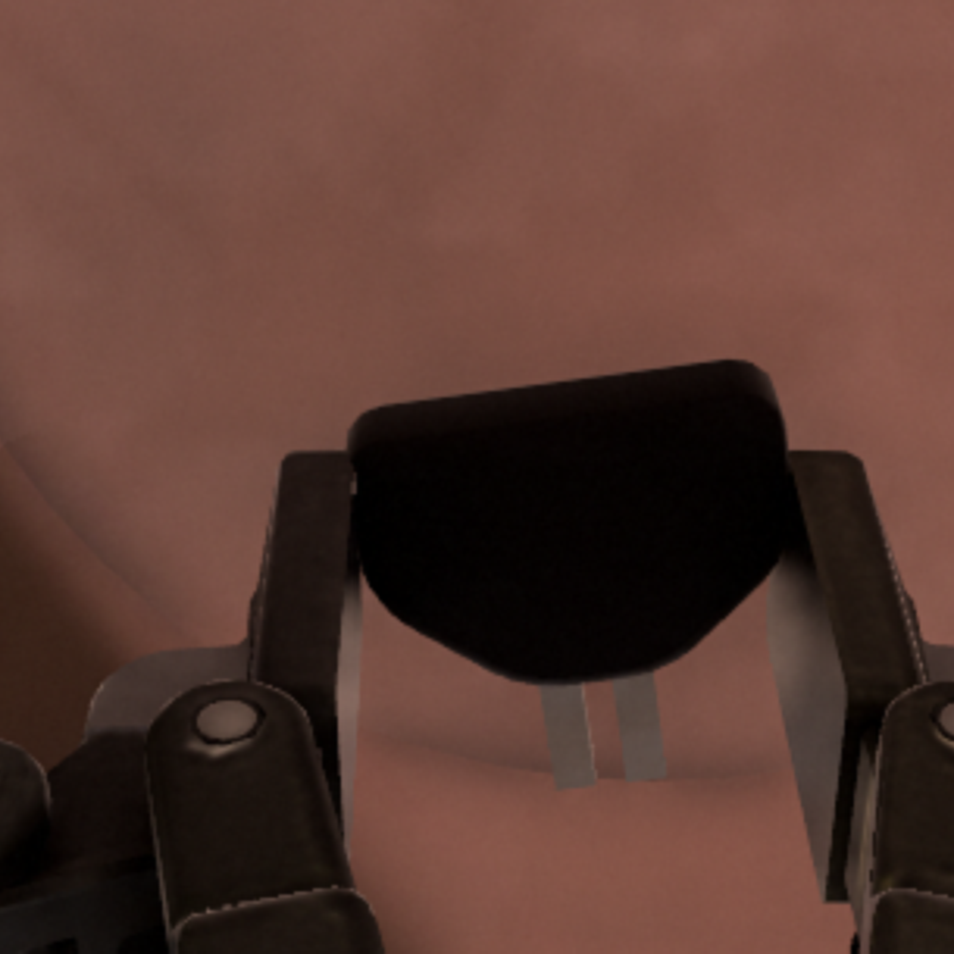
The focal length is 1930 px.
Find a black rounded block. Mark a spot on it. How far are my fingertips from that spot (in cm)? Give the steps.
Where the fingertips would meet: pixel (564, 527), depth ≈ 18.2 cm
Black rounded block: pixel (511, 502), depth ≈ 17.2 cm
Ahead = object depth − fingertip depth = 17.2 − 18.2 = -1.0 cm
Right of the fingertips ≈ -0.5 cm
Down from the fingertips ≈ -0.3 cm
Total distance = √(ahead² + right² + down²) = √((-1.0)² + (-0.5)² + (-0.3)²) = 1.2 cm
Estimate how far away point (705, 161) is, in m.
0.20
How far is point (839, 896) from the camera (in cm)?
15.2
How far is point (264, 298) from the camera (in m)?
0.21
